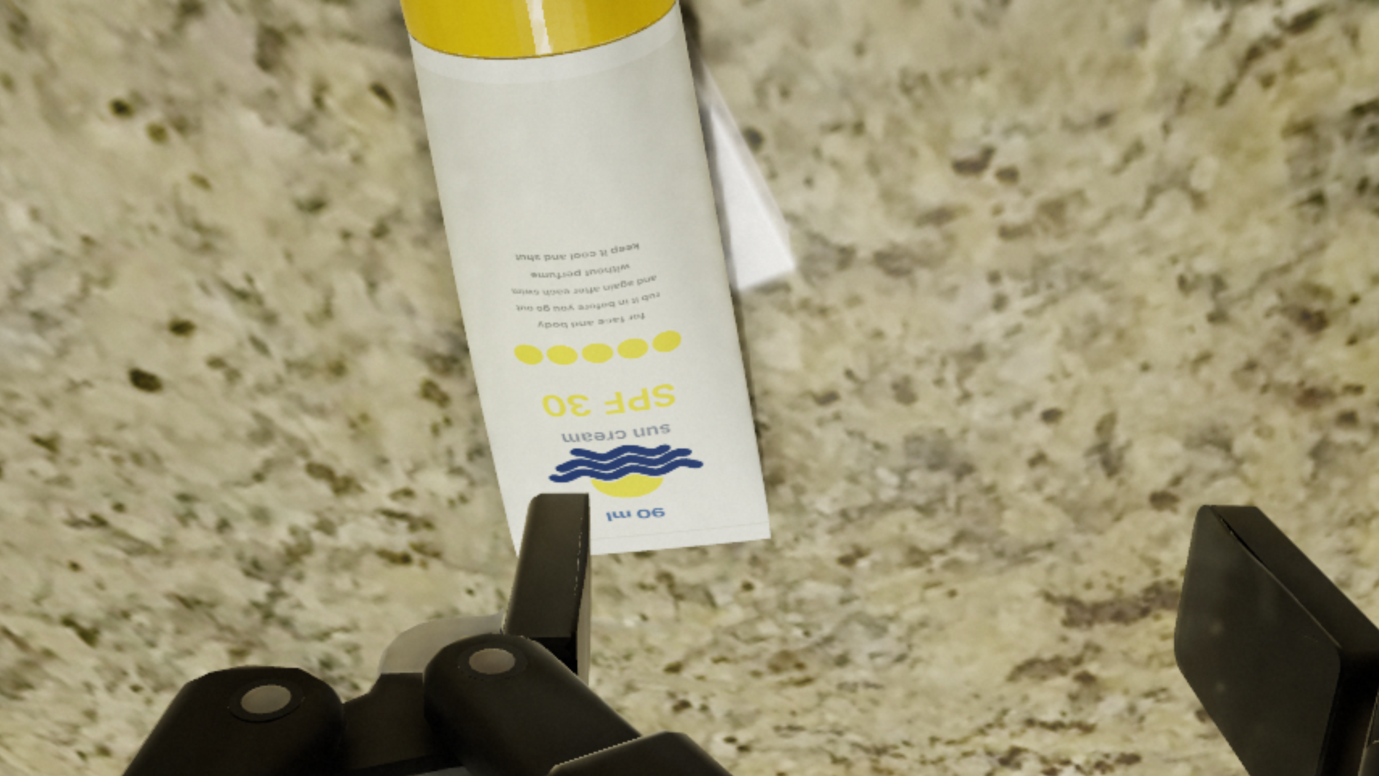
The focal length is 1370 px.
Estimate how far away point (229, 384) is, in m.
0.285
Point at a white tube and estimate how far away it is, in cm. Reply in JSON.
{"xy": [515, 129], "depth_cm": 21.4}
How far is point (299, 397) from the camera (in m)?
0.287
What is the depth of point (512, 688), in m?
0.115
